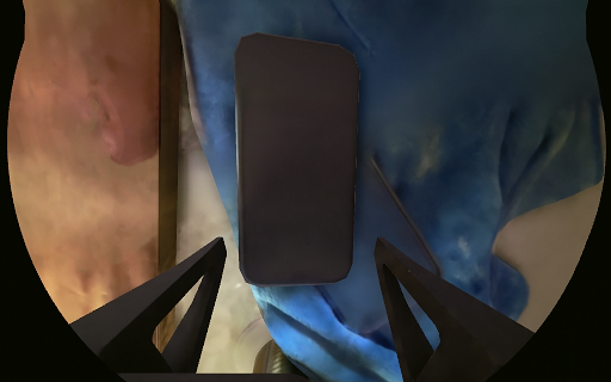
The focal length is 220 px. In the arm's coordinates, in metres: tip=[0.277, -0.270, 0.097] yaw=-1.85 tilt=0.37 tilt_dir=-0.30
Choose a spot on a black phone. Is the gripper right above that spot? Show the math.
Black phone: pixel (297, 155)
Spot straight below the gripper: (300, 234)
Offset right in the picture ~ -0.001 m
Offset up in the picture ~ 0.052 m
Picture right, in the arm's axes = (cos(yaw), sin(yaw)) = (cos(-1.85), sin(-1.85)) = (-0.276, -0.961)
Picture up, in the arm's axes = (-sin(yaw), cos(yaw)) = (0.961, -0.276)
Move = offset right * picture right + offset up * picture up = -0.001 * (-0.276, -0.961) + 0.052 * (0.961, -0.276) = (0.050, -0.013) m
Goal = tip + move = (0.277, -0.270) + (0.050, -0.013) = (0.327, -0.283) m
Length of the move = sqrt(0.050**2 + (-0.013)**2) = 0.052 m
Lined up (within 0.02 m)? 0.052 >= 0.02, so no
